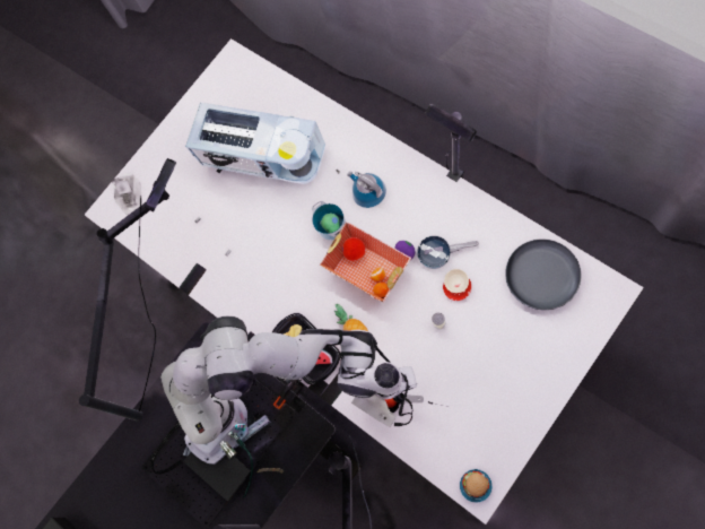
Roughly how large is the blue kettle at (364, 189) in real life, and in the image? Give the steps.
Physical span ≈ 12.0 cm
Edges: (352, 189), (386, 189)
Apparent span = 386 - 352 = 34 px
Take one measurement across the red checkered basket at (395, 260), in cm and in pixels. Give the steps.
Physical span ≈ 26.5 cm
Edges: (332, 242), (397, 280)
Apparent span = √((397 - 332)² + (280 - 242)²) = 75 px
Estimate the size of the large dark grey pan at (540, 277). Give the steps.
Physical span ≈ 24.1 cm
Edges: (517, 248), (569, 300)
Apparent span = √((569 - 517)² + (300 - 248)²) = 74 px
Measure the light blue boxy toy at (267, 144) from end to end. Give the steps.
Physical span ≈ 49.0 cm
Edges: (190, 131), (324, 154)
Apparent span = √((324 - 190)² + (154 - 131)²) = 136 px
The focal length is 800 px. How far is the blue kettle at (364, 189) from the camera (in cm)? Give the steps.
Distance from the camera = focal length · physical span / apparent span = 800 · 12.0 / 34 = 282.4 cm
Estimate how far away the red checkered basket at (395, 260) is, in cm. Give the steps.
Distance from the camera = focal length · physical span / apparent span = 800 · 26.5 / 75 = 282.7 cm
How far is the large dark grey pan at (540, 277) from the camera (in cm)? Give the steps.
Distance from the camera = focal length · physical span / apparent span = 800 · 24.1 / 74 = 260.5 cm
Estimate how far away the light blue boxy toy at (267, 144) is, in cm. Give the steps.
Distance from the camera = focal length · physical span / apparent span = 800 · 49.0 / 136 = 288.2 cm
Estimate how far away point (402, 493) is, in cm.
323.8
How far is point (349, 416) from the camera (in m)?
2.620
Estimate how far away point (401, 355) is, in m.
2.658
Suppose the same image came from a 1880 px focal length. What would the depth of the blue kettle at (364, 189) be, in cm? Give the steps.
Distance from the camera = focal length · physical span / apparent span = 1880 · 12.0 / 34 = 663.5 cm
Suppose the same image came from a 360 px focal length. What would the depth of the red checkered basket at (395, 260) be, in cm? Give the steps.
Distance from the camera = focal length · physical span / apparent span = 360 · 26.5 / 75 = 127.2 cm
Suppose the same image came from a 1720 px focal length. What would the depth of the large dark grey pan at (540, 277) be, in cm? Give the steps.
Distance from the camera = focal length · physical span / apparent span = 1720 · 24.1 / 74 = 560.2 cm
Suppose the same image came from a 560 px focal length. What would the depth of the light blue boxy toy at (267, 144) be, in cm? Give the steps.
Distance from the camera = focal length · physical span / apparent span = 560 · 49.0 / 136 = 201.8 cm
